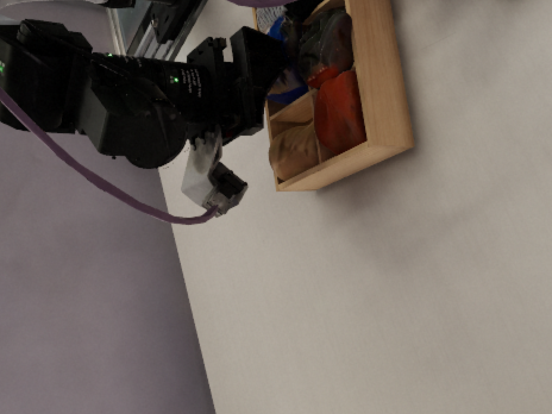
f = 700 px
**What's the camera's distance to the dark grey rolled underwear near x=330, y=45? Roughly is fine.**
about 0.63 metres

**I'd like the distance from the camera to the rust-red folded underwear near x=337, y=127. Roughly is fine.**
about 0.64 metres

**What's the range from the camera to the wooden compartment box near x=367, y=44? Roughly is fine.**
about 0.63 metres

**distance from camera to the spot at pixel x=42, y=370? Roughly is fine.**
about 0.96 metres

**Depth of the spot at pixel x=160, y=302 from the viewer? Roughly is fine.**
about 1.10 metres

